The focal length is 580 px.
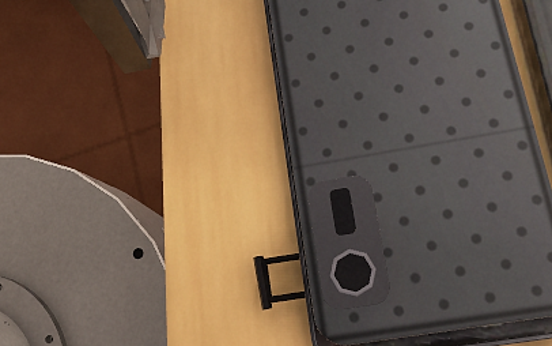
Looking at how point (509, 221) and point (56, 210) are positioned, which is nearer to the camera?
point (509, 221)

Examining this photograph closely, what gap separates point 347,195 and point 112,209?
1.793ft

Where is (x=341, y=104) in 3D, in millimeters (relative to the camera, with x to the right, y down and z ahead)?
(20, -21, 178)

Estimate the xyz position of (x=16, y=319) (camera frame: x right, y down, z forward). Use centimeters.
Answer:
(-28.3, 15.9, 65.4)

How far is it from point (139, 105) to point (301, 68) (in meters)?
0.949

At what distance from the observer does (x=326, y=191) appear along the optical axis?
0.563ft

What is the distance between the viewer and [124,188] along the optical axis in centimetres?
105.7

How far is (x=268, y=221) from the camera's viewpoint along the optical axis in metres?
0.188

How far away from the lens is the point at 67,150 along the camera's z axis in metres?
1.094

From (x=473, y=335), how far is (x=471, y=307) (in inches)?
0.41

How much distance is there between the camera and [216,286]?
0.611ft

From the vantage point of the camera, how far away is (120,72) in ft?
3.650

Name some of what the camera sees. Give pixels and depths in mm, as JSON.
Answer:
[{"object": "grey phone back cover", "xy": [388, 173], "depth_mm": 170}]

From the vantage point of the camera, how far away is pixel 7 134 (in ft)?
3.688

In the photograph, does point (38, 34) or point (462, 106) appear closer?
point (462, 106)

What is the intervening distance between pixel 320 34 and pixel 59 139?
1011 millimetres

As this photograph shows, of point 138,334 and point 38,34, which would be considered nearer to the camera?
point 138,334

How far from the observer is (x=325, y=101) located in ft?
0.586
